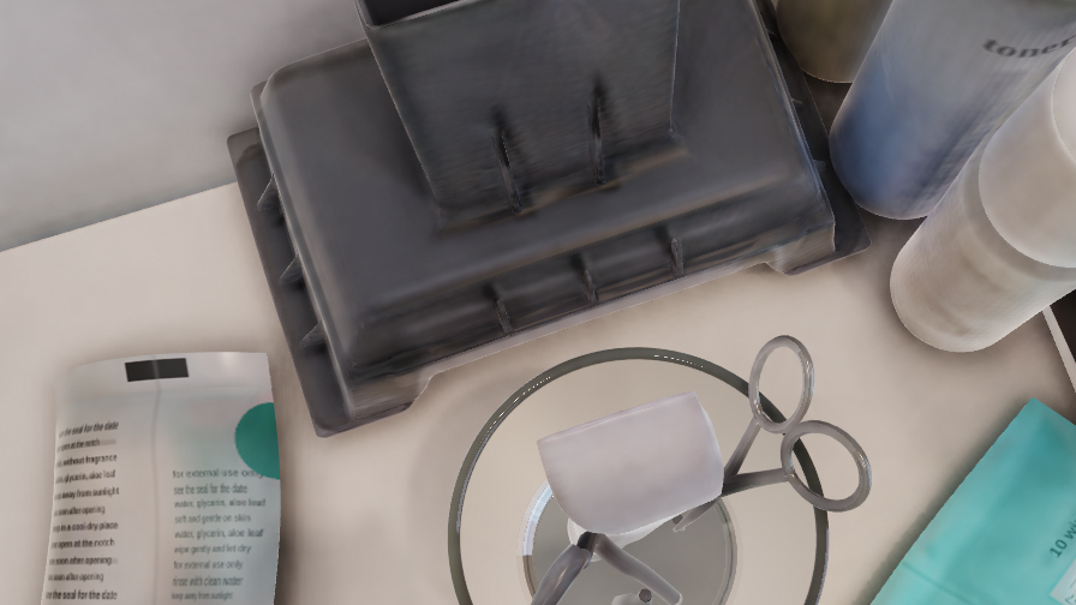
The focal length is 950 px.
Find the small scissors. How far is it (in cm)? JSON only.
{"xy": [733, 480], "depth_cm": 21.0}
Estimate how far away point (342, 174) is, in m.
0.250
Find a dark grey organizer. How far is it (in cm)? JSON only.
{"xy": [578, 193], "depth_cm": 25.1}
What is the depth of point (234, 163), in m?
0.302
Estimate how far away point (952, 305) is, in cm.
26.5
